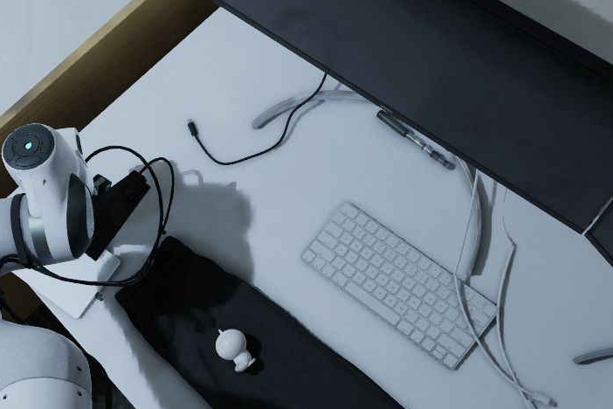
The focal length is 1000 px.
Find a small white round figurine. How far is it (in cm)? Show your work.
Location: (237, 352)
Edge pixels: (219, 332), (250, 364)
Apparent span = √((250 - 219)² + (364 - 332)²) = 45 px
Physical span ≈ 6.5 cm
Depth = focal length × physical span / apparent span = 1000 × 6.5 / 45 = 144.4 cm
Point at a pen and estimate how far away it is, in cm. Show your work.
Location: (380, 114)
Edge pixels: (378, 112), (451, 167)
Apparent span = √((451 - 378)² + (167 - 112)²) = 91 px
Physical span ≈ 14.2 cm
Depth = focal length × physical span / apparent span = 1000 × 14.2 / 91 = 156.0 cm
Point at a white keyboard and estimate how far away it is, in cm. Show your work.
Location: (435, 311)
Edge pixels: (323, 227), (475, 341)
Apparent span = √((475 - 323)² + (341 - 227)²) = 190 px
Physical span ≈ 27.6 cm
Depth = focal length × physical span / apparent span = 1000 × 27.6 / 190 = 145.3 cm
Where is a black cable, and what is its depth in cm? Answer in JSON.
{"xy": [191, 128], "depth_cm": 163.0}
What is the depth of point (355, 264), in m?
1.508
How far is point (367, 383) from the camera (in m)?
1.443
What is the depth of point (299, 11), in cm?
131.8
